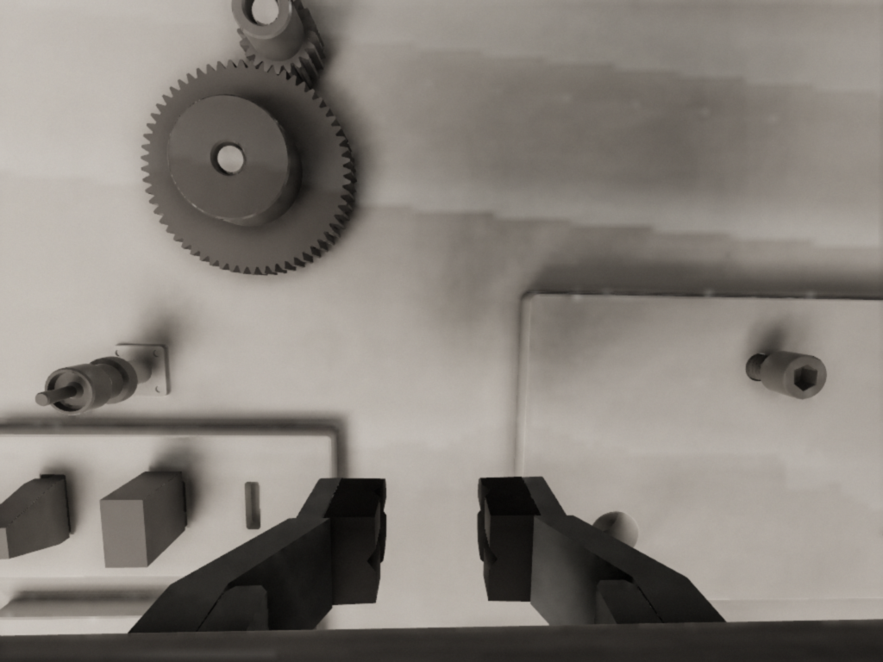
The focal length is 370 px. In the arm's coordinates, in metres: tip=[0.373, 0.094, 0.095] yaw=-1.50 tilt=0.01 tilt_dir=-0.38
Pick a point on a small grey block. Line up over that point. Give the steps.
Small grey block: at (148, 506)
Spot straight below the gripper: (431, 431)
Gap right in the image ≈ -0.083 m
Gap up in the image ≈ -0.013 m
Image right, in the arm's axes = (cos(yaw), sin(yaw)) = (cos(-1.50), sin(-1.50)) = (0.071, -0.997)
Image up, in the arm's axes = (-sin(yaw), cos(yaw)) = (0.997, 0.071)
Move = gap right * image right + gap up * image up = -0.083 * (0.071, -0.997) + (-0.013) * (0.997, 0.071) = (-0.019, 0.082) m
Goal = tip + move = (0.373, 0.094) + (-0.019, 0.082) = (0.354, 0.176) m
Length of the move = sqrt((-0.019)^2 + 0.082^2) = 0.084 m
Lined up before the move (within 0.02 m)? 0.084 >= 0.02, so no
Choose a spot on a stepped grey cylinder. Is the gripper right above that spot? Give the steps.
Stepped grey cylinder: at (79, 388)
Spot straight below the gripper: (431, 431)
Gap right in the image ≈ -0.097 m
Gap up in the image ≈ 0.023 m
Image right, in the arm's axes = (cos(yaw), sin(yaw)) = (cos(-1.50), sin(-1.50)) = (0.071, -0.997)
Image up, in the arm's axes = (-sin(yaw), cos(yaw)) = (0.997, 0.071)
Move = gap right * image right + gap up * image up = -0.097 * (0.071, -0.997) + 0.023 * (0.997, 0.071) = (0.016, 0.098) m
Goal = tip + move = (0.373, 0.094) + (0.016, 0.098) = (0.389, 0.192) m
Length of the move = sqrt(0.016^2 + 0.098^2) = 0.099 m
Lined up (within 0.02 m)? 0.099 >= 0.02, so no
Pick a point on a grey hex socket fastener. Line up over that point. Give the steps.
Grey hex socket fastener: at (798, 375)
Spot straight below the gripper: (431, 431)
Gap right in the image ≈ 0.109 m
Gap up in the image ≈ 0.026 m
Image right, in the arm's axes = (cos(yaw), sin(yaw)) = (cos(-1.50), sin(-1.50)) = (0.071, -0.997)
Image up, in the arm's axes = (-sin(yaw), cos(yaw)) = (0.997, 0.071)
Move = gap right * image right + gap up * image up = 0.109 * (0.071, -0.997) + 0.026 * (0.997, 0.071) = (0.034, -0.107) m
Goal = tip + move = (0.373, 0.094) + (0.034, -0.107) = (0.407, -0.013) m
Length of the move = sqrt(0.034^2 + (-0.107)^2) = 0.112 m
Lined up before the move (within 0.02 m)? 0.112 >= 0.02, so no
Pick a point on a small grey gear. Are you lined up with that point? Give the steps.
Small grey gear: at (282, 46)
Spot straight below the gripper: (431, 431)
Gap right in the image ≈ -0.042 m
Gap up in the image ≈ 0.118 m
Image right, in the arm's axes = (cos(yaw), sin(yaw)) = (cos(-1.50), sin(-1.50)) = (0.071, -0.997)
Image up, in the arm's axes = (-sin(yaw), cos(yaw)) = (0.997, 0.071)
Move = gap right * image right + gap up * image up = -0.042 * (0.071, -0.997) + 0.118 * (0.997, 0.071) = (0.115, 0.050) m
Goal = tip + move = (0.373, 0.094) + (0.115, 0.050) = (0.488, 0.144) m
Length of the move = sqrt(0.115^2 + 0.050^2) = 0.125 m
Lined up (within 0.02 m)? 0.125 >= 0.02, so no
